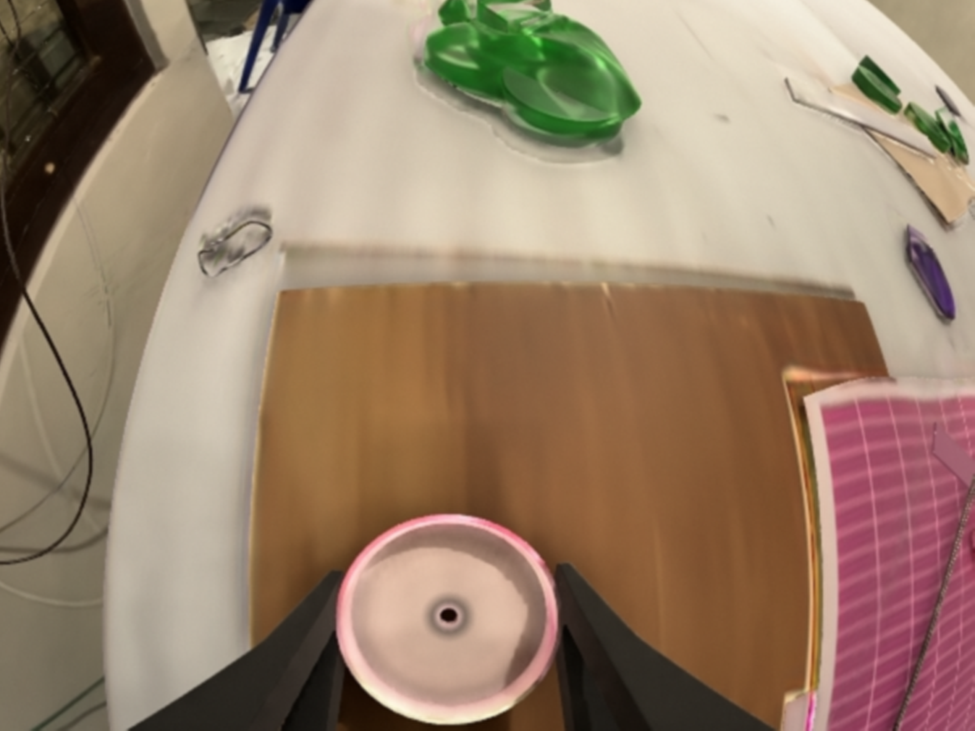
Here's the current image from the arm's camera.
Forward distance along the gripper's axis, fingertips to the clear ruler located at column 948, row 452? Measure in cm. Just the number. 3.1
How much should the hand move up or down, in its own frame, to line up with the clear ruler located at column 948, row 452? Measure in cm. down by 1.2
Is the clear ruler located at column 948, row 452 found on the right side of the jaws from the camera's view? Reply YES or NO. YES
